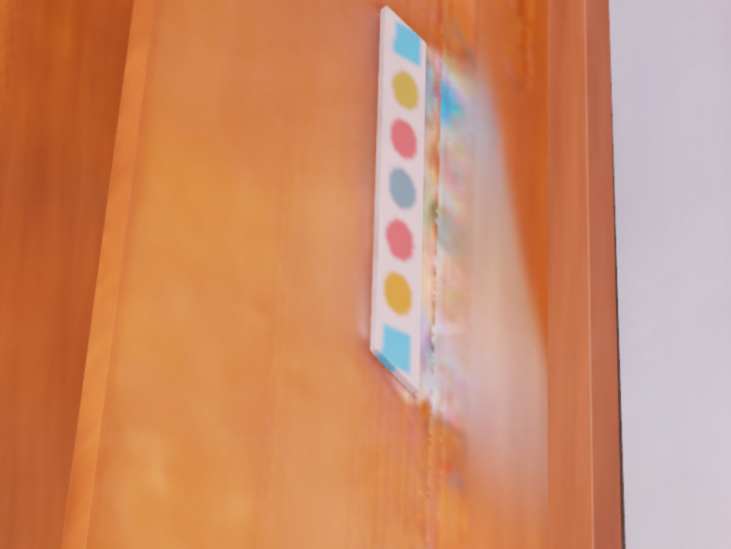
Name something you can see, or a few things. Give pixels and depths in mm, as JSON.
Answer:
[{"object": "thin multicoloured box", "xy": [395, 193], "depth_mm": 943}]

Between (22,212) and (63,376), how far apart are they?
0.385ft

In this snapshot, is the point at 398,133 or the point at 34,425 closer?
the point at 398,133

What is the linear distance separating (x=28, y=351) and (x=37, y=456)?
0.234 feet

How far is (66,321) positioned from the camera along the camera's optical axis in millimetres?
1300

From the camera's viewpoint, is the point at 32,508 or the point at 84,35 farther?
the point at 84,35

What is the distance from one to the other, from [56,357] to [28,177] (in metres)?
0.130

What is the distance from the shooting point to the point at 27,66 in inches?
53.66

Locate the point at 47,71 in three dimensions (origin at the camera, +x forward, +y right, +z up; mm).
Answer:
(1373, -224, 143)

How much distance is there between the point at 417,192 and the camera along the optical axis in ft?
3.133

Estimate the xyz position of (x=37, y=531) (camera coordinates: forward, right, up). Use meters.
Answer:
(1.223, -0.205, -0.161)

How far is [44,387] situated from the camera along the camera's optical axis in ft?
4.161

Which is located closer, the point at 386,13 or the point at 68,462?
the point at 386,13

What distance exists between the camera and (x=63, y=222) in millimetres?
1331

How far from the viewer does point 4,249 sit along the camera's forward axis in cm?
128.9

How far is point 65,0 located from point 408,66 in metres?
0.495

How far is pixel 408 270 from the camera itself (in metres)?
0.929

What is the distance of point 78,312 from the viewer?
1.310m
